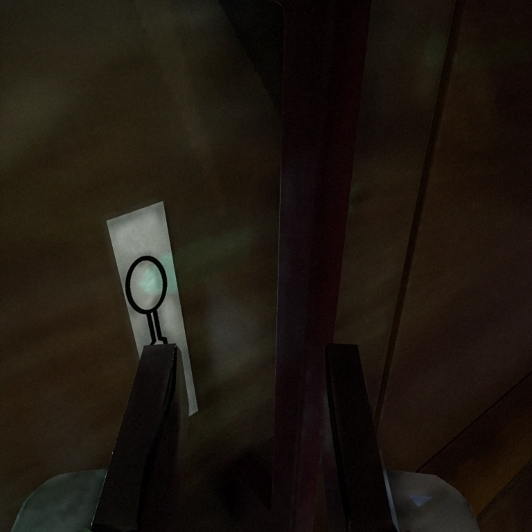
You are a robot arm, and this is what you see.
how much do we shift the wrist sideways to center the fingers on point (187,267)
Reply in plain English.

The lateral offset of point (187,267) from the gripper fingertips is 0.016 m left.

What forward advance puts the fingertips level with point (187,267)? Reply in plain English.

Along the gripper's pointing direction, point (187,267) lies ahead of the fingertips by 0.029 m.

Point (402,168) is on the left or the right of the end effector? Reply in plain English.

To bring the tool in line with point (402,168), nudge it right.

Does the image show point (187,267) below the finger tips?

No.

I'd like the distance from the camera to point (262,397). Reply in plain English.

Point (262,397) is at a depth of 0.174 m.

